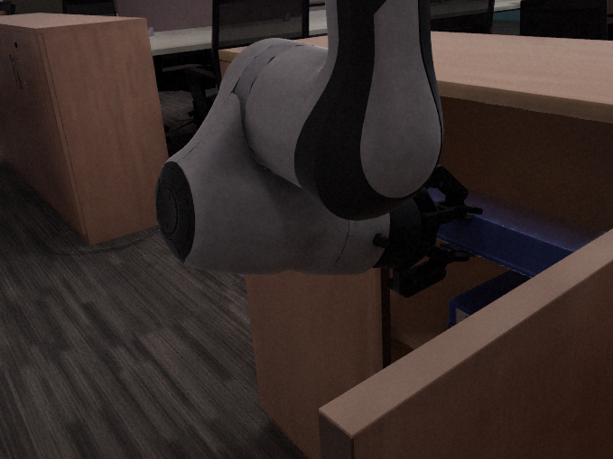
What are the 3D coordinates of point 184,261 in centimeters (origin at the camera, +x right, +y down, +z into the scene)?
(-8.5, 2.2, 41.3)

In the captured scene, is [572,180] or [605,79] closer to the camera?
[605,79]

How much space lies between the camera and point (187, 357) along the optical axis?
1.722 m

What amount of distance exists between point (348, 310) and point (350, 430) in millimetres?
785

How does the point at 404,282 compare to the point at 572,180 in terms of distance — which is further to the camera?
the point at 572,180

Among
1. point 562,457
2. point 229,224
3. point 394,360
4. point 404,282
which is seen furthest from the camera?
point 394,360

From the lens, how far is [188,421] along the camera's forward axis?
147.8 cm

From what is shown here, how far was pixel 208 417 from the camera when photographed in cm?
148.4

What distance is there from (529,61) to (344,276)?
1.410ft

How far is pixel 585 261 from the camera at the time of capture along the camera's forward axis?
0.972 feet

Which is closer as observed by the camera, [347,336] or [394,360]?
[347,336]

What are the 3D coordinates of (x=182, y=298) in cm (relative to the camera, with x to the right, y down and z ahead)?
(-42.4, 23.4, 203.9)

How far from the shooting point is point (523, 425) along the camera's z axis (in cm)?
28.2

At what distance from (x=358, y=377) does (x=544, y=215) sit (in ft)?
1.455

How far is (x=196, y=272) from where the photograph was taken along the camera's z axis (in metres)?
2.204

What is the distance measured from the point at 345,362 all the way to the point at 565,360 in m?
0.766

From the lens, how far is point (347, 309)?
0.983 metres

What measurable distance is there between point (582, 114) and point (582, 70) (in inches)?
6.62

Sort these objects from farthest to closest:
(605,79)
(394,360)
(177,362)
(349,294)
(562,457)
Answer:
(177,362), (394,360), (349,294), (605,79), (562,457)

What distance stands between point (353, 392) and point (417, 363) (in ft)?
0.098

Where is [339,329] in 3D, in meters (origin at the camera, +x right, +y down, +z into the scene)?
(0.058, 0.172, 1.021)

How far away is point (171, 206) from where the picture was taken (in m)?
0.403

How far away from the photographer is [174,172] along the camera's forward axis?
1.298 feet
